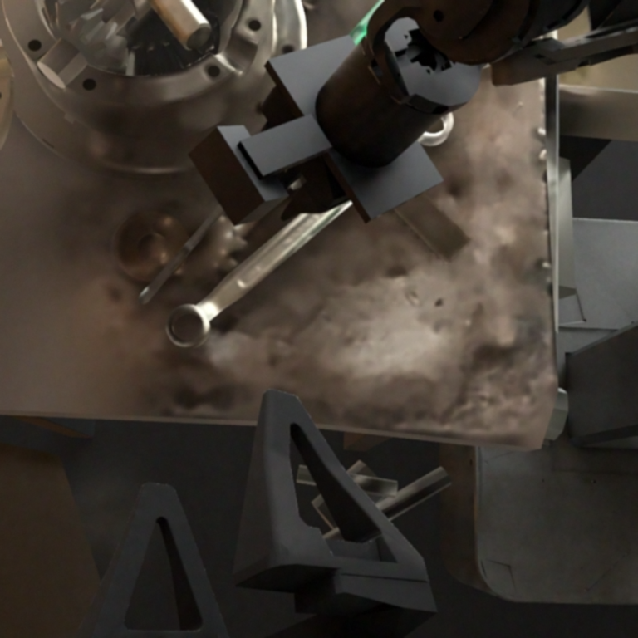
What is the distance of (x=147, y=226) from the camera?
1.635 feet

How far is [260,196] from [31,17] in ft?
0.72

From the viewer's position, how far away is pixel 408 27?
0.36 meters

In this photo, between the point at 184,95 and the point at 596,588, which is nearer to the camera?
the point at 184,95

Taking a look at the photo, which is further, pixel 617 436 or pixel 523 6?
pixel 617 436

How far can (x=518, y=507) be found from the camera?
927 mm

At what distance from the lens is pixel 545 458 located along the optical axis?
0.94 meters

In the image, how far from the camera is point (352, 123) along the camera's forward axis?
383mm

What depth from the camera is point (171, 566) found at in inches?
12.28

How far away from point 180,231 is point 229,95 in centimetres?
9.4

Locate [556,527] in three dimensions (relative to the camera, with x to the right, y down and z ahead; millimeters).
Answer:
(293, 258, 924)

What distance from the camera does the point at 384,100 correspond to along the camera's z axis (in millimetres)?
363

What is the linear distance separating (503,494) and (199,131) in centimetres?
63.5

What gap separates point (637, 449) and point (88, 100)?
80.5cm

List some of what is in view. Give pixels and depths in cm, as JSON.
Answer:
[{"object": "dished washer", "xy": [125, 237], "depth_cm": 49.4}, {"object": "silver wrench", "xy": [277, 250], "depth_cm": 49.2}, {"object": "notched metal shaft", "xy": [193, 27], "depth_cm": 42.7}, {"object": "green screwdriver", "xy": [161, 279], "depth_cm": 48.2}]

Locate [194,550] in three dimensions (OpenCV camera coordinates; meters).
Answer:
(-0.052, 0.098, 0.315)

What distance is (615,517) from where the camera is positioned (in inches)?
36.71

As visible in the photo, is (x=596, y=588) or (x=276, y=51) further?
(x=596, y=588)
